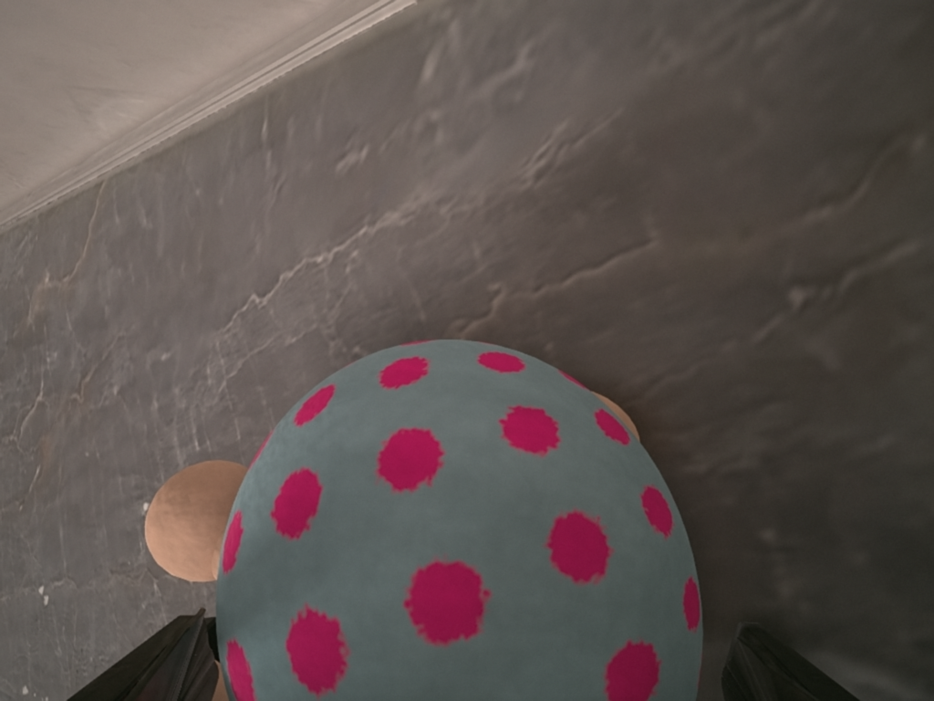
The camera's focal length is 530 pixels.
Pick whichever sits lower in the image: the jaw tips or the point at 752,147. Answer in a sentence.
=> In the image, the jaw tips appear lower than the point at 752,147.
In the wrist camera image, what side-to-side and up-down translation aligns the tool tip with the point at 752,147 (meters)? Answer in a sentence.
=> You point straight at the point at 752,147 after moving 0.061 metres to the right and 0.080 metres up.
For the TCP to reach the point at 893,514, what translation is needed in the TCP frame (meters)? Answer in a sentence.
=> The TCP reaches the point at 893,514 after a tool-frame translation of 0.077 metres to the right, 0.020 metres up and 0.012 metres forward.
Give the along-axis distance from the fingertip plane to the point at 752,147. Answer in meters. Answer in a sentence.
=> Projected onto the approach axis, the distance from the fingertips to the point at 752,147 comes to 0.056 metres.
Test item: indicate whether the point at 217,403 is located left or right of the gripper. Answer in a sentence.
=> The lateral correction needed for the point at 217,403 is to the left.
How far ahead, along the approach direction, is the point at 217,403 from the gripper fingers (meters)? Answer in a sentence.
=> The forward distance from the fingertips along the gripper's axis to the point at 217,403 is 0.118 metres.
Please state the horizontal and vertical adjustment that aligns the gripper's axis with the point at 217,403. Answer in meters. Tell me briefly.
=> Shift 0.097 metres to the left and 0.017 metres down.
